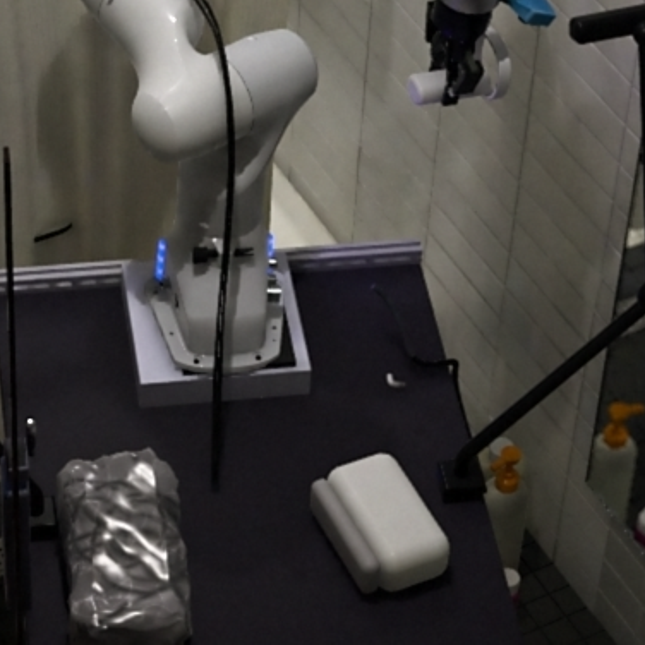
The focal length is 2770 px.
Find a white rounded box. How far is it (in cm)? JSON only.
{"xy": [378, 494], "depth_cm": 335.5}
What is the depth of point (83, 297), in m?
3.67
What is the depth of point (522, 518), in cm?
436.3
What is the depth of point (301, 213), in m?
5.03
